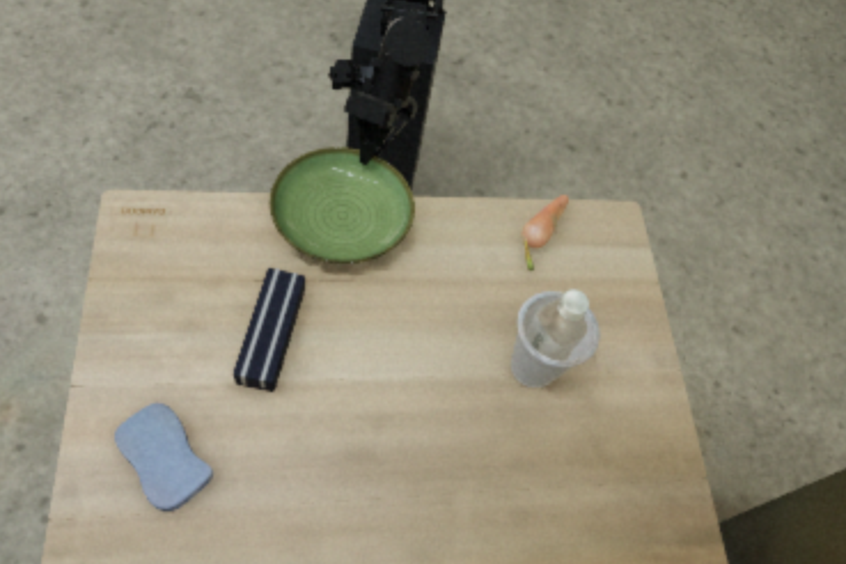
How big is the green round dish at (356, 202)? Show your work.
Actual size ≈ 20.0 cm
Opposite edges: (271, 205), (414, 205)
Size in pixels = 414 − 271 = 143 px
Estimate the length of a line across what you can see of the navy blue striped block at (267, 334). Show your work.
Actual size ≈ 16.3 cm
Opposite edges: (252, 387), (287, 270)
Size in pixels = √((287 − 252)² + (387 − 270)²) = 122 px
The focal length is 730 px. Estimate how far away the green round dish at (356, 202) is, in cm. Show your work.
Depth = focal length × actual size ÷ size in pixels = 730 × 20.0 ÷ 143 = 102.1 cm
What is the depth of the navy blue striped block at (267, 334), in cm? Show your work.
Depth = focal length × actual size ÷ size in pixels = 730 × 16.3 ÷ 122 = 97.5 cm
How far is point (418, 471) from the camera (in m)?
0.907
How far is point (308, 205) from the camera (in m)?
1.049
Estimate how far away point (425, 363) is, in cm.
97.7
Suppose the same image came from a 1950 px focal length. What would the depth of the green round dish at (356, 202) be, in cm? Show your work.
Depth = focal length × actual size ÷ size in pixels = 1950 × 20.0 ÷ 143 = 272.7 cm
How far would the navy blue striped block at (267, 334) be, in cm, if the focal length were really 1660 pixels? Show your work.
Depth = focal length × actual size ÷ size in pixels = 1660 × 16.3 ÷ 122 = 221.8 cm
